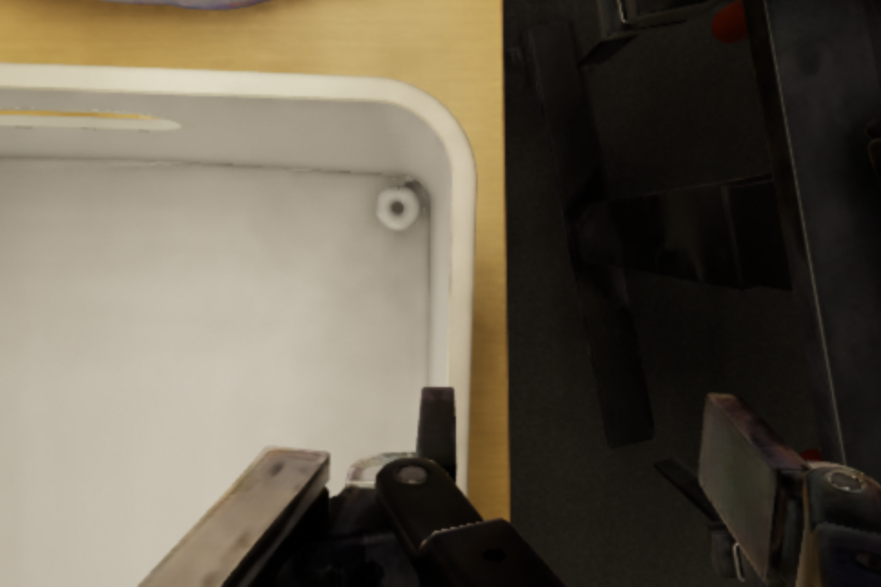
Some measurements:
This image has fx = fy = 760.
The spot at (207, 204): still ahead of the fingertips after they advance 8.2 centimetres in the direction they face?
Yes
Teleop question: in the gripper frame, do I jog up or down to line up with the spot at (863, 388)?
down
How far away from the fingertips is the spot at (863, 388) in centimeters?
17.3
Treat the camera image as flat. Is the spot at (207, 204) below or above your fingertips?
Above
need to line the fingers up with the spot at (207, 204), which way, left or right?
left
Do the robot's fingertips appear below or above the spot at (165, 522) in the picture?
Above
